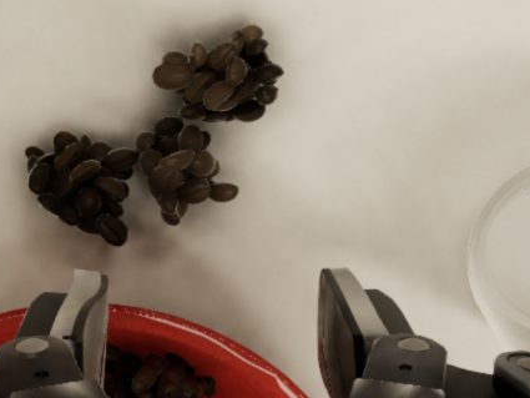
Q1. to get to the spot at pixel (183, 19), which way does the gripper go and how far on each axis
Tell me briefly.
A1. Head 0.6 centimeters to the left, 5.4 centimeters up and 9.8 centimeters forward.

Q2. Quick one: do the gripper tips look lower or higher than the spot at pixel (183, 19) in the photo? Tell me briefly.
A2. In the photo, the gripper tips appear lower than the spot at pixel (183, 19).

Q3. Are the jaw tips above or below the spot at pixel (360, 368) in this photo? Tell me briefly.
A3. In the photo, the jaw tips are above the spot at pixel (360, 368).

